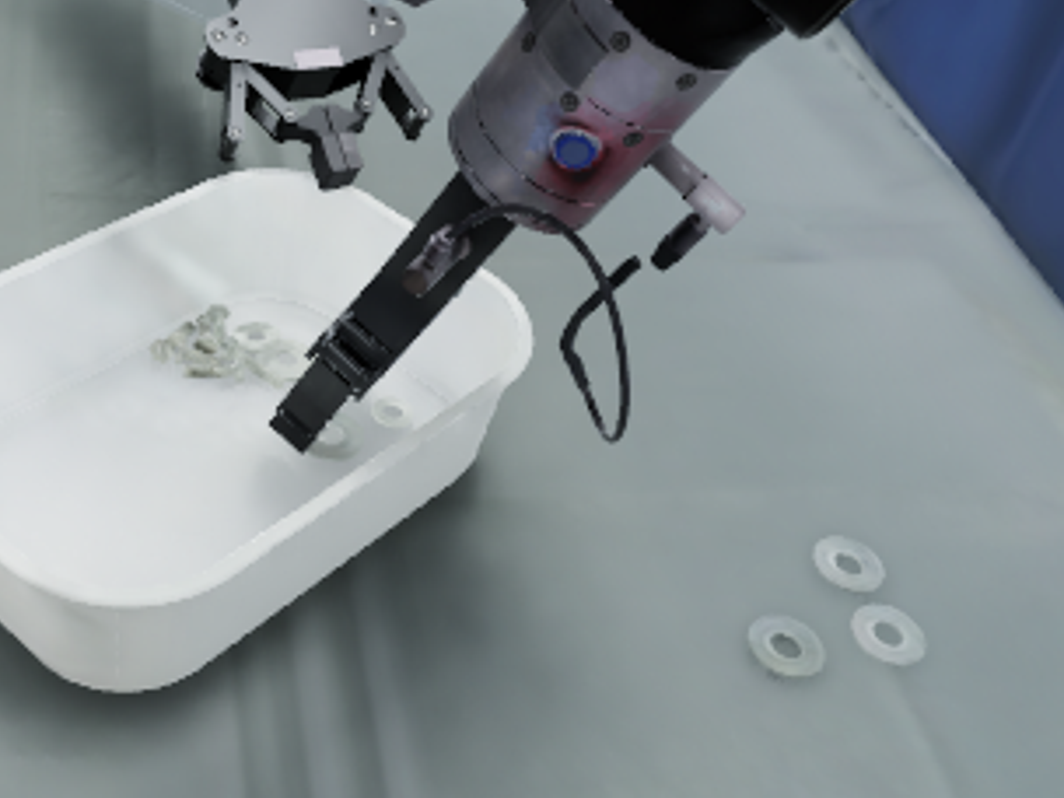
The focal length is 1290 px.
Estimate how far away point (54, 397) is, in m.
0.529
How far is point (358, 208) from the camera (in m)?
0.554
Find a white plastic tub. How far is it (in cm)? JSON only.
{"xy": [117, 512], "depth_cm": 49.2}
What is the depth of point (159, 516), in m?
0.494
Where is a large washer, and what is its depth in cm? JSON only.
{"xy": [803, 670], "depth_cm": 48.5}
